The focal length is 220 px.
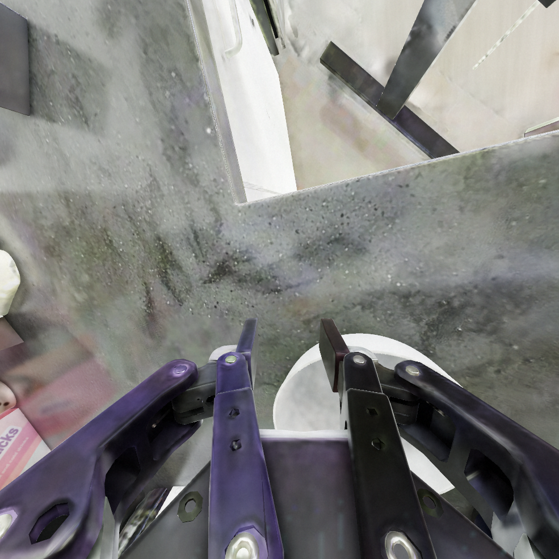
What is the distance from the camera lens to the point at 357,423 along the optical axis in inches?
2.28

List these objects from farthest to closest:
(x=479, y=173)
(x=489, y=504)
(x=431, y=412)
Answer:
(x=479, y=173)
(x=431, y=412)
(x=489, y=504)

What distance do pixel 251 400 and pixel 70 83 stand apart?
0.348m

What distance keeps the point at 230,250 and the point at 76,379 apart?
38.0 cm

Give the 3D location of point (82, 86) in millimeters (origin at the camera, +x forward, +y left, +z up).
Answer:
(219, 199, 194)

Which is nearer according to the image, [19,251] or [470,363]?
[470,363]

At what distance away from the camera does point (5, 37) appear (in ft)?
0.664

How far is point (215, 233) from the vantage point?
23.8 centimetres

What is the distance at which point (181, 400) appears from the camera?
0.081 meters

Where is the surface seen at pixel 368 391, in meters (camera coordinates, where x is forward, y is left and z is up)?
(0.069, -0.027, -0.035)

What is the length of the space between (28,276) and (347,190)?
453mm

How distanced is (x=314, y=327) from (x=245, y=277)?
0.095 metres

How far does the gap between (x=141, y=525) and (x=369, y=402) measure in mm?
545

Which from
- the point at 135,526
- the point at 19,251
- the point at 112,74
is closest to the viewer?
the point at 112,74

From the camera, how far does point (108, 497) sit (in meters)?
0.061

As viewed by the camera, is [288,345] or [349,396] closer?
[349,396]

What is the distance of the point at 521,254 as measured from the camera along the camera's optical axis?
0.615 feet

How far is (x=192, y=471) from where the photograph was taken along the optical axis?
38.3cm

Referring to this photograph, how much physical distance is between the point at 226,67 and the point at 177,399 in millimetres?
412

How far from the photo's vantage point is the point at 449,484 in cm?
19.4

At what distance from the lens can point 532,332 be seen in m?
0.204

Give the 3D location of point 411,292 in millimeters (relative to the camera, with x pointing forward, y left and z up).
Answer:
(215, -127, -13)

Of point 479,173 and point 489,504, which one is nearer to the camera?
point 489,504
